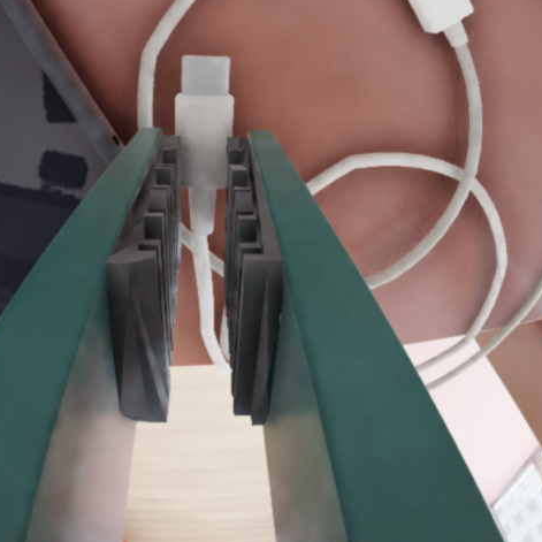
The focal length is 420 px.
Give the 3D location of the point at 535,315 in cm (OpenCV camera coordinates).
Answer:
(11.0, 2.1, 15.2)

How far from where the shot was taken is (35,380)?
0.023m

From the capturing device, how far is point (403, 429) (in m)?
0.023

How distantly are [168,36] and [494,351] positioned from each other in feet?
0.953

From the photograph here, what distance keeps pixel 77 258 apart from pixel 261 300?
17 millimetres

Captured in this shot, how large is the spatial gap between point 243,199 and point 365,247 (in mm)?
79

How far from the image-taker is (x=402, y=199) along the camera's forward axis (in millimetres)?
113

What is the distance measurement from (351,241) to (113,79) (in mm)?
77

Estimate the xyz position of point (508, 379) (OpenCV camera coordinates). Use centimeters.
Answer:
(16.5, 7.8, 25.7)

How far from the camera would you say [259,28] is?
83 millimetres

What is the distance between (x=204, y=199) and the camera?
77 mm

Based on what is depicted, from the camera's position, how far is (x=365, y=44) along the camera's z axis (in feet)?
0.289

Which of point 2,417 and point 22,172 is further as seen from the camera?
point 22,172

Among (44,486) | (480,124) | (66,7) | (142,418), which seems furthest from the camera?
(480,124)

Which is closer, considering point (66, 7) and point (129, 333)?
point (129, 333)

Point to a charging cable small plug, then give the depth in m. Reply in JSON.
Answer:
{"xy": [203, 153], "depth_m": 0.072}

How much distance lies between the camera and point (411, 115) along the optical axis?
3.92 inches

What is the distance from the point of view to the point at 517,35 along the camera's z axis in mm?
89
